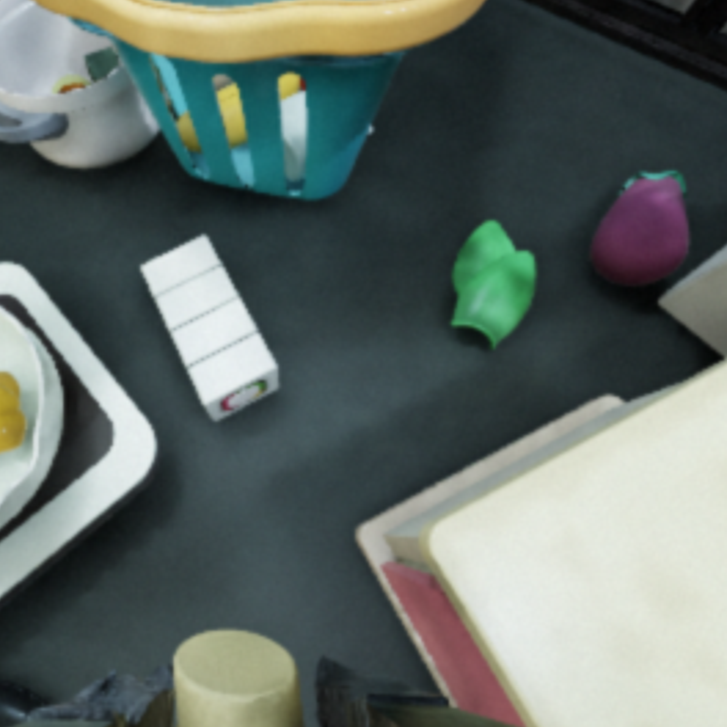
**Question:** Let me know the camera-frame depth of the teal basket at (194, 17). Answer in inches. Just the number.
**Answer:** 5

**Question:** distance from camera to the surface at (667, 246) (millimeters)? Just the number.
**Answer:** 256

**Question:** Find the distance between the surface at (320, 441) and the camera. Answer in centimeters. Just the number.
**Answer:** 22

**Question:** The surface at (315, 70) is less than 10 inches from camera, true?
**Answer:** Yes

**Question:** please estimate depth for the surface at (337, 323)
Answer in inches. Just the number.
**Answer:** 10

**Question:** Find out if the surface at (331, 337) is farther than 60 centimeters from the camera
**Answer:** No

